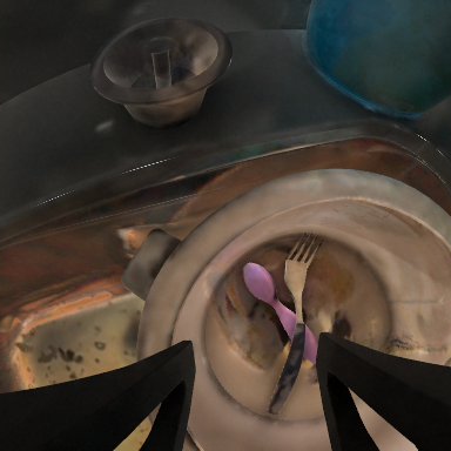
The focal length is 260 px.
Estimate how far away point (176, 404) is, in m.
0.062
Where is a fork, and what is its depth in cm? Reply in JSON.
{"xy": [297, 342], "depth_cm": 21.6}
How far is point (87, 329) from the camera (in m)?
0.213
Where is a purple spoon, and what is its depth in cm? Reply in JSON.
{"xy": [256, 277], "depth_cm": 24.2}
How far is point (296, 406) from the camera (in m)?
0.212
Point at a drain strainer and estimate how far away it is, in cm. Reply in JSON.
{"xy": [172, 60], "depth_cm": 11.7}
